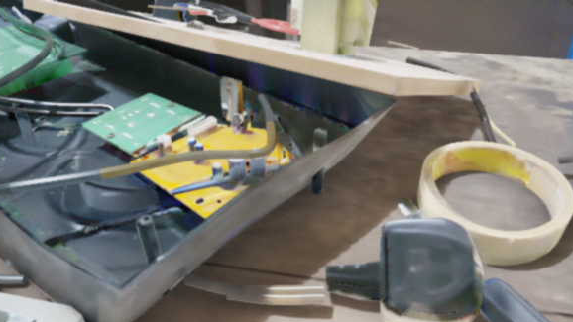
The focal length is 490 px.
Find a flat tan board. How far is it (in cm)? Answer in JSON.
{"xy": [318, 47], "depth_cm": 35.0}
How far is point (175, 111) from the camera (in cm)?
31.2
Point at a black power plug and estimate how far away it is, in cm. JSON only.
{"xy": [421, 275], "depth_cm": 23.3}
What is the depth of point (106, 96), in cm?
40.2
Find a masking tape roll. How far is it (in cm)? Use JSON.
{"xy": [441, 164], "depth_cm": 31.6}
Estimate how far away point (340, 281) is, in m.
0.241
